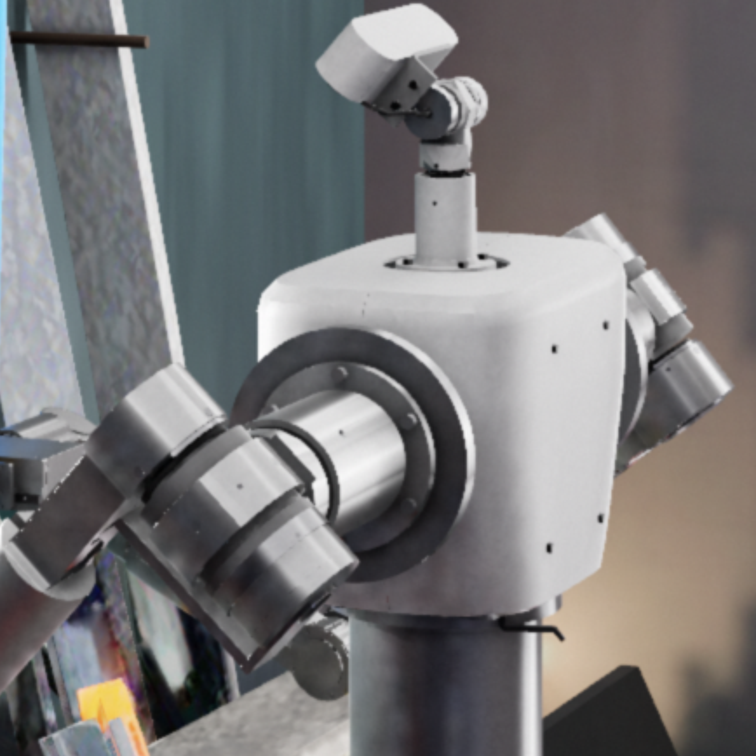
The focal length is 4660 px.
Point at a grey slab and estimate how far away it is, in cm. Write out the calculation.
Pixel: (115, 246)
Edges: (67, 233), (160, 217)
Apparent size = √((160 - 67)² + (233 - 217)²) = 94 px
True size ≈ 10.5 cm
Depth = focal length · true size / apparent size = 4660 · 10.5 / 94 = 520.5 cm
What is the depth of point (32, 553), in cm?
303.4
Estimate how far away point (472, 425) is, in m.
3.156
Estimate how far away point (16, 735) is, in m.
4.787
